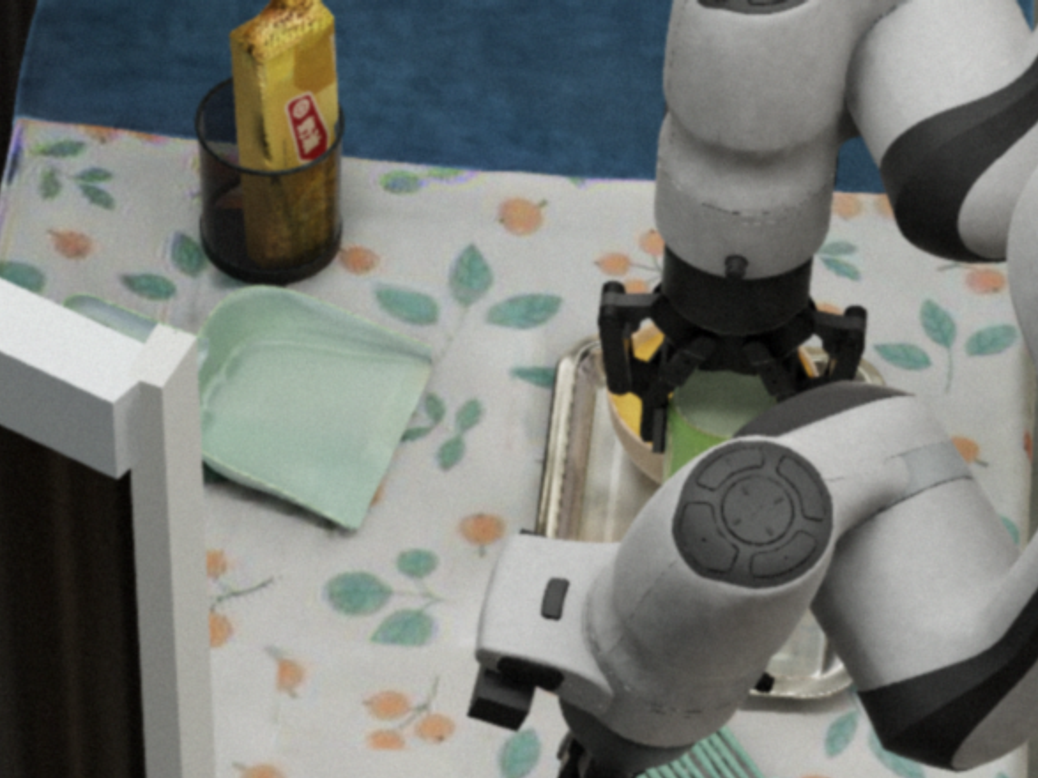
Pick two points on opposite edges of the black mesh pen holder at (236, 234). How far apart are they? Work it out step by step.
Real span ≈ 7.9 cm
Edge pixels: (200, 180), (341, 182)
Span in pixels = √((341 - 200)² + (182 - 180)²) = 141 px
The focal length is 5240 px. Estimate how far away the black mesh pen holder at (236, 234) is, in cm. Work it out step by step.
Distance from the camera = focal length · real span / span in pixels = 5240 · 7.9 / 141 = 293.6 cm
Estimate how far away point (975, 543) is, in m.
2.359
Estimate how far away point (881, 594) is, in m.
2.352
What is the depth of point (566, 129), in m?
3.061
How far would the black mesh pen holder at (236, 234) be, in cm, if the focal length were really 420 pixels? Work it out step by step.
Distance from the camera = focal length · real span / span in pixels = 420 · 7.9 / 141 = 23.5 cm
